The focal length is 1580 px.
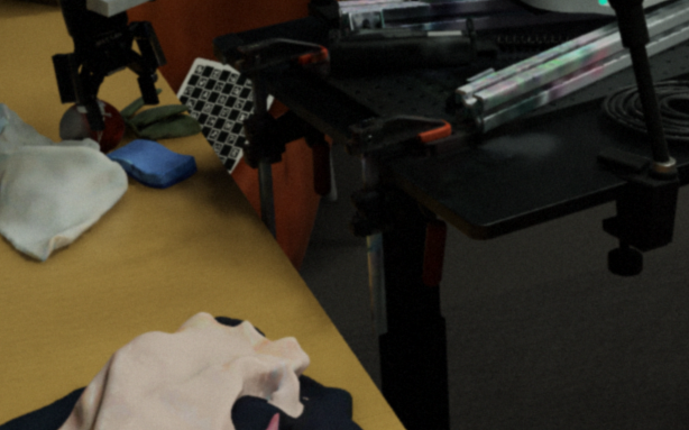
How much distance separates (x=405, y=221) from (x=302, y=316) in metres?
0.181

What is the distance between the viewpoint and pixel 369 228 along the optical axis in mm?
1606

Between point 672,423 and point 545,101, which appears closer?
point 545,101

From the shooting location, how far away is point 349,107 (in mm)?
1716

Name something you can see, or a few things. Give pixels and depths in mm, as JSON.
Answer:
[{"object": "blue sponge", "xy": [159, 172], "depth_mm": 1951}, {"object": "white cloth", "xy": [34, 171], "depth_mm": 1906}]

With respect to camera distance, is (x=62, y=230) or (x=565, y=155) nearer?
(x=565, y=155)

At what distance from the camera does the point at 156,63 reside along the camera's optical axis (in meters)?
2.020

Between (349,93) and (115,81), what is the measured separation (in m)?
0.670

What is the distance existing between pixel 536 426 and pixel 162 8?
0.958 meters

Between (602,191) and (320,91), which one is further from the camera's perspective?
(320,91)

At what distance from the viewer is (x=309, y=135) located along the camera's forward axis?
1.850 meters

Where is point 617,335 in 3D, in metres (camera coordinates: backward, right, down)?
(-2.987, 0.523, 0.230)

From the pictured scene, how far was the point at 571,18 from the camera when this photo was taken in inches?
73.83

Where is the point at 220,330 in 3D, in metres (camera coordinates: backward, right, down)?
(-1.515, -0.118, 0.110)

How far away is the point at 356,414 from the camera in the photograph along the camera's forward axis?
1486mm

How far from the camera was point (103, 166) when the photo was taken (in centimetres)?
191.6

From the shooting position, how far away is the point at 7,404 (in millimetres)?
1548

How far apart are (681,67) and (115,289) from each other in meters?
0.670
